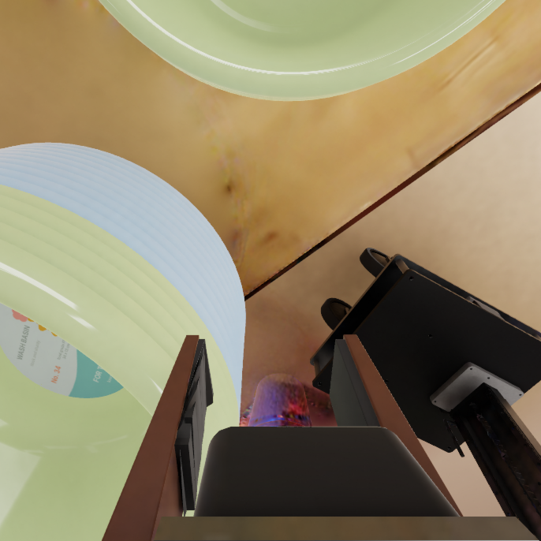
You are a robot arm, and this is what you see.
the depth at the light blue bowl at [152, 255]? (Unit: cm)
About 18.8 cm
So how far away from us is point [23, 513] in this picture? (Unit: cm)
About 31.0 cm
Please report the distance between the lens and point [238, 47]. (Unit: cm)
About 22.8 cm
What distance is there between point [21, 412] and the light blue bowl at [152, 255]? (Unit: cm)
About 28.4 cm
